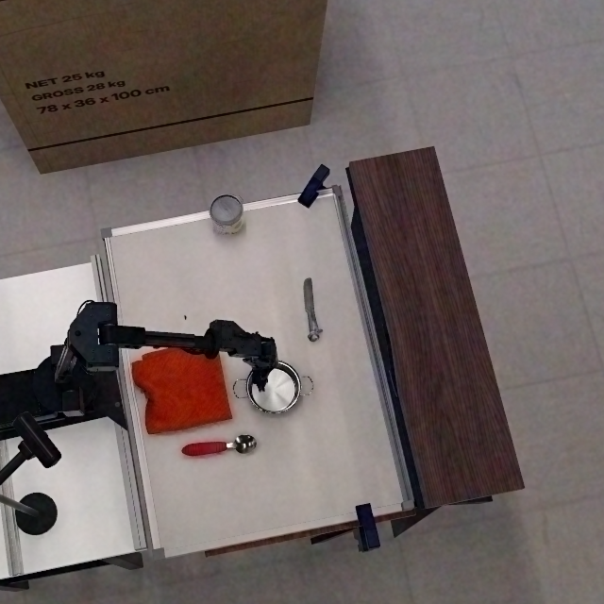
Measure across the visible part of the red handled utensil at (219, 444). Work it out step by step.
True span ≈ 13.1 cm
Endpoints: (184, 446), (256, 443)
Span in the image = sqrt((256 - 184)^2 + (446 - 443)^2) = 72 px
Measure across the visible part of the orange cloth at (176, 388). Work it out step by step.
True span ≈ 14.7 cm
Endpoints: (144, 395), (223, 379)
Span in the image = sqrt((223 - 144)^2 + (395 - 379)^2) = 81 px
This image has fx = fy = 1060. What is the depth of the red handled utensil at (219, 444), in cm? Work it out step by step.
Depth = focal length * true span / span in the image = 1060 * 13.1 / 72 = 192.9 cm
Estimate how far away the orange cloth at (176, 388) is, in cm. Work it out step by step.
Depth = focal length * true span / span in the image = 1060 * 14.7 / 81 = 192.4 cm
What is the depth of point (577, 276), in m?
2.77
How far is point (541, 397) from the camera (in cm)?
267.6
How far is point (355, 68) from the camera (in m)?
2.95
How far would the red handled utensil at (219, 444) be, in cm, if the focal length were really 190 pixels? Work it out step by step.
Depth = focal length * true span / span in the image = 190 * 13.1 / 72 = 34.6 cm
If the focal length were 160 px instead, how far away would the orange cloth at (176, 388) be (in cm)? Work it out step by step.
Depth = focal length * true span / span in the image = 160 * 14.7 / 81 = 29.0 cm
